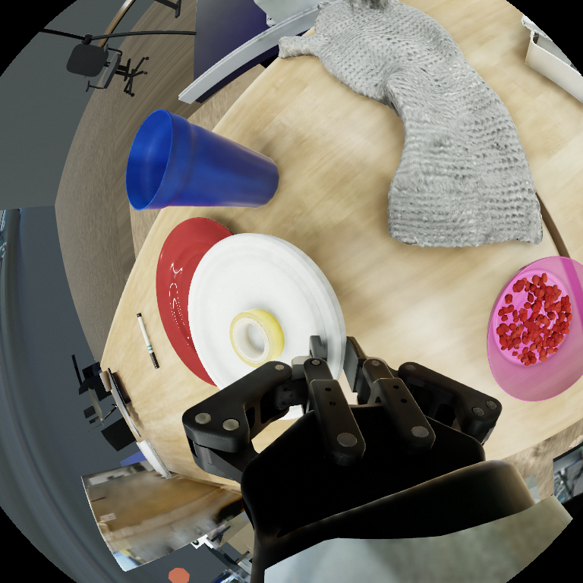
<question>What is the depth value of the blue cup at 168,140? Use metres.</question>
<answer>0.191 m</answer>
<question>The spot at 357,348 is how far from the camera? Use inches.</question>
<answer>5.6 in</answer>
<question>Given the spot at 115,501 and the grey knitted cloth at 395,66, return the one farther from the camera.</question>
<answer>the spot at 115,501</answer>
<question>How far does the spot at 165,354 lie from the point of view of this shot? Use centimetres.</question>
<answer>48.9 cm</answer>
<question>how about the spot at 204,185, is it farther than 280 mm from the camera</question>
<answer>no</answer>
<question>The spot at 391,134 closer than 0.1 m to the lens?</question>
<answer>no</answer>
